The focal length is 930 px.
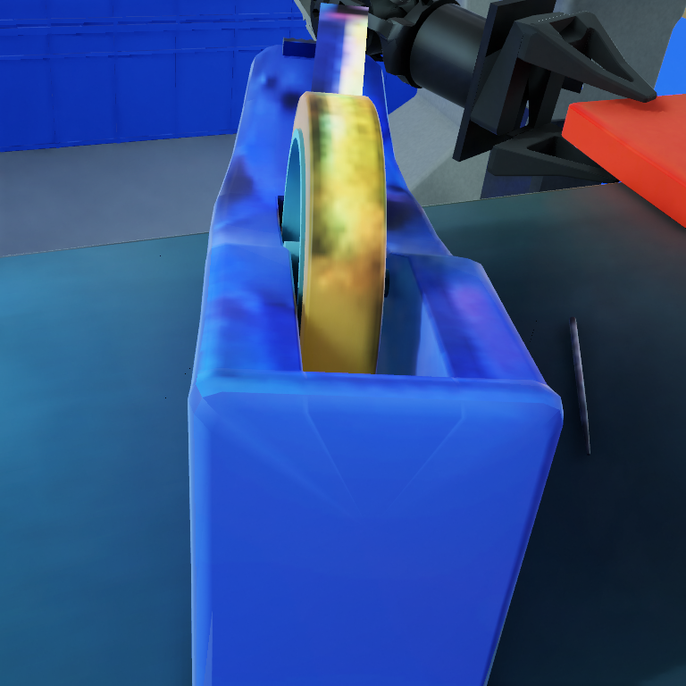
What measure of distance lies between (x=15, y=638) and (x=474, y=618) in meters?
0.118

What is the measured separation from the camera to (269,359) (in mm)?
185

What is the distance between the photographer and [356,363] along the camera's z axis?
0.695 feet

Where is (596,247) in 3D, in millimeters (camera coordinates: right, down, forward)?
(121, -45, 444)

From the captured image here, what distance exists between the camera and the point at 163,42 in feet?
7.395

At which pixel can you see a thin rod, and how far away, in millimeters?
[580,380], 349 millimeters

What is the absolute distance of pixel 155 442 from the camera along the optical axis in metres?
0.301

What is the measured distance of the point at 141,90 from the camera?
229.9 cm

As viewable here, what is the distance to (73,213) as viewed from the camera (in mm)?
2036

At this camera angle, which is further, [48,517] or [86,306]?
[86,306]

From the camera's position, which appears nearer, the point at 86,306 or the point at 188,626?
the point at 188,626

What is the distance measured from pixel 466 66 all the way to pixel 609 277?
22.2 cm

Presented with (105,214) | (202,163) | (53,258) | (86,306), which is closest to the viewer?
(86,306)

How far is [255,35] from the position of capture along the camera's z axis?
2346mm

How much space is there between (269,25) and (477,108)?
188.9cm

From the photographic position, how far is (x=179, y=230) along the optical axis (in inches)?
79.65

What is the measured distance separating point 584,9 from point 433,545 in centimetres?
102.5

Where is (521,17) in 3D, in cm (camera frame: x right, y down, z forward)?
(10.9, -20.0, 57.3)
